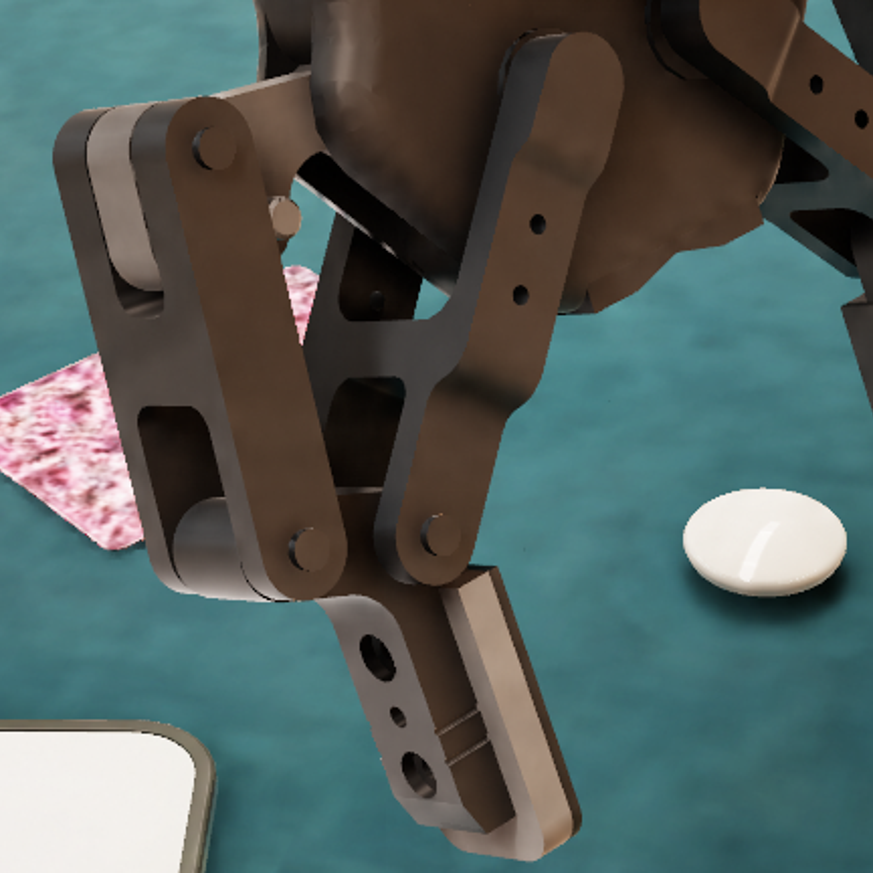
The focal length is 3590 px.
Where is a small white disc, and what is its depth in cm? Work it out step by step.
Pixel: (789, 548)
Opposite edges: (683, 542), (846, 542)
Apparent size = 846 - 683 = 163 px
Real size: about 3.0 cm
Depth = focal length * real size / apparent size = 3590 * 3.0 / 163 = 66.1 cm
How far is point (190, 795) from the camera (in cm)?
59.8
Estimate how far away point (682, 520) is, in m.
0.673
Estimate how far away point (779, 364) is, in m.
0.717
